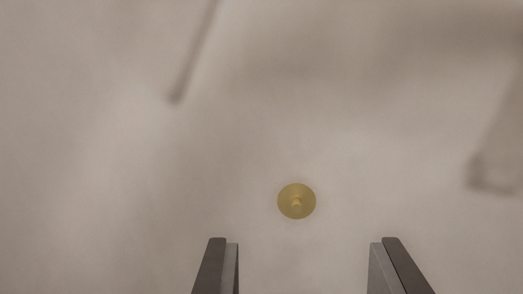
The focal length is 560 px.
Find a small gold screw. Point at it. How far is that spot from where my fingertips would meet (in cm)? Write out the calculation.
Where the fingertips would meet: pixel (303, 271), depth ≈ 14.4 cm
Small gold screw: pixel (304, 203), depth ≈ 17.0 cm
Forward = object depth - fingertip depth = 17.0 - 14.4 = 2.6 cm
Right of the fingertips ≈ 0.2 cm
Down from the fingertips ≈ -1.5 cm
Straight-line distance = sqrt(forward^2 + right^2 + down^2) = sqrt(2.6^2 + 0.2^2 + (-1.5)^2) = 3.0 cm
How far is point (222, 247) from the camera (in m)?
0.137
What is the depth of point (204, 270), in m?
0.126
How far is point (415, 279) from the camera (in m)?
0.122
